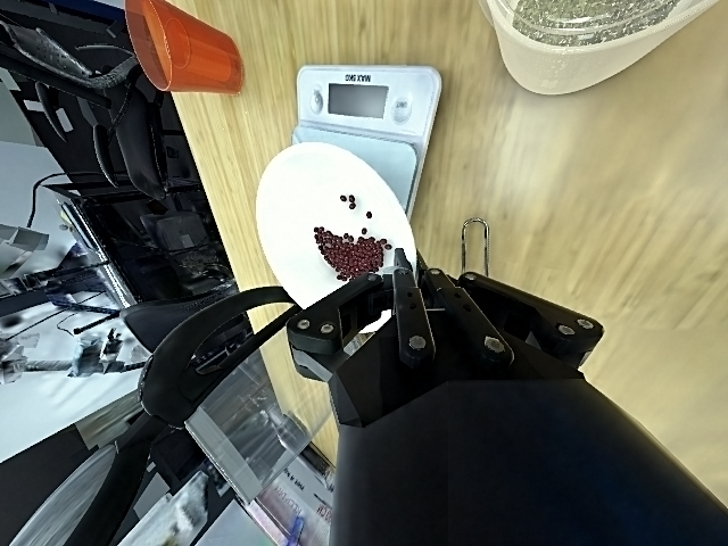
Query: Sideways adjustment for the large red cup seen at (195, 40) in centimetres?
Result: left by 20.5
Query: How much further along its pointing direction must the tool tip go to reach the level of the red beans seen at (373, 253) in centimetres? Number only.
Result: 3.0
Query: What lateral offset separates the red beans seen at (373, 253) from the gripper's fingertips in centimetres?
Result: left by 2.4
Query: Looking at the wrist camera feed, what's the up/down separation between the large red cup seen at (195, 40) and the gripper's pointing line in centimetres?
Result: up by 17.1
